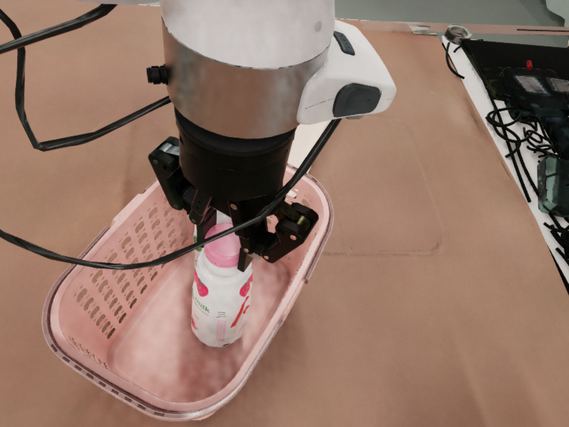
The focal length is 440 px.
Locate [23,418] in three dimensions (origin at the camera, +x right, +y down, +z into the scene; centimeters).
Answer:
(-28.2, 22.1, 48.3)

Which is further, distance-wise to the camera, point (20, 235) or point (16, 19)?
point (16, 19)

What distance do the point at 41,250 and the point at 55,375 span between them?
31.5cm

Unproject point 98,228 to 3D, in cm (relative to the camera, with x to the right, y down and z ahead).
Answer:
(-26.5, 2.2, 63.0)

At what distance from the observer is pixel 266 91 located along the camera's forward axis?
0.689ft

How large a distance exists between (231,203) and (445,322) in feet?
1.42

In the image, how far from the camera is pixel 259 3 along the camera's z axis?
6.96 inches

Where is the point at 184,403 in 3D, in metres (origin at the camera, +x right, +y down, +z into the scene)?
(-0.080, 0.153, 0.358)

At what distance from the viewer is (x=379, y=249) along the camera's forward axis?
676 mm

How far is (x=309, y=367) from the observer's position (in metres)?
0.56

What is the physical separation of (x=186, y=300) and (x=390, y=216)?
350mm

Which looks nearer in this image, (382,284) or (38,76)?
(382,284)

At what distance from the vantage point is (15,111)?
0.74 metres

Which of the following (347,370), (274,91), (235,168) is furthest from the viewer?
(347,370)

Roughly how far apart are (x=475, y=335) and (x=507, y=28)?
2.925 feet

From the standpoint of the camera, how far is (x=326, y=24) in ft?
0.67

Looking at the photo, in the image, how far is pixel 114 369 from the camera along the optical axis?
51.8 centimetres

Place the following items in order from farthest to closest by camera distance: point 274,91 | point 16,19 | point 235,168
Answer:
1. point 16,19
2. point 235,168
3. point 274,91

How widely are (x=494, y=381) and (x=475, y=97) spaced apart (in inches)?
24.47

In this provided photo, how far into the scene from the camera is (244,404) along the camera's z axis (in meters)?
0.52

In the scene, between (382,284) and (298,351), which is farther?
(382,284)

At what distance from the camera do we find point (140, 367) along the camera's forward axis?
52.5 centimetres

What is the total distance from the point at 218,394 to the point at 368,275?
338mm
